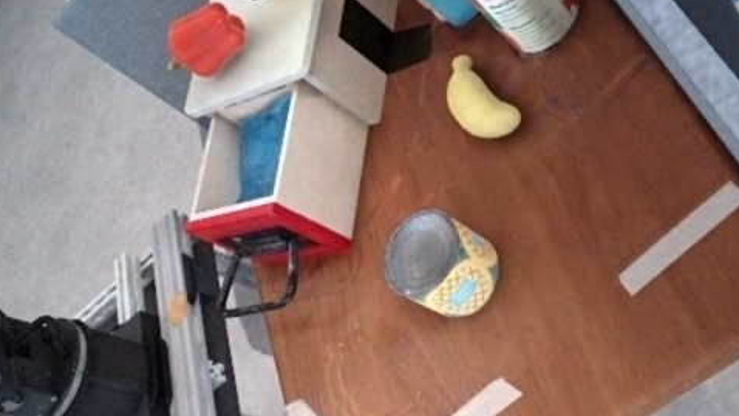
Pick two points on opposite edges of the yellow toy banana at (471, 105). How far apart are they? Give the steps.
Actual size ≈ 3.4 cm
Endpoints: (456, 120), (488, 90)
Size in pixels = √((488 − 456)² + (120 − 90)²) = 44 px
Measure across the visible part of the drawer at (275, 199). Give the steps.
Actual size ≈ 13.9 cm
Endpoints: (196, 188), (355, 212)
Size in pixels = √((355 − 196)² + (212 − 188)²) = 161 px
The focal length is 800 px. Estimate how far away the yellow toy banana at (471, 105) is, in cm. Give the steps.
Depth = focal length × actual size / size in pixels = 800 × 3.4 / 44 = 61.8 cm
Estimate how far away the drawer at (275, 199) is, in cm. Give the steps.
Depth = focal length × actual size / size in pixels = 800 × 13.9 / 161 = 69.1 cm
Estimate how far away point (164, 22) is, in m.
0.870
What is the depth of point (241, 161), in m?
0.718
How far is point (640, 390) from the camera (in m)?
0.487
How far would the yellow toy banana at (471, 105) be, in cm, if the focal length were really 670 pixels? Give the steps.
Depth = focal length × actual size / size in pixels = 670 × 3.4 / 44 = 51.8 cm
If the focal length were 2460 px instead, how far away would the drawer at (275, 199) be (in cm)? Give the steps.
Depth = focal length × actual size / size in pixels = 2460 × 13.9 / 161 = 212.4 cm
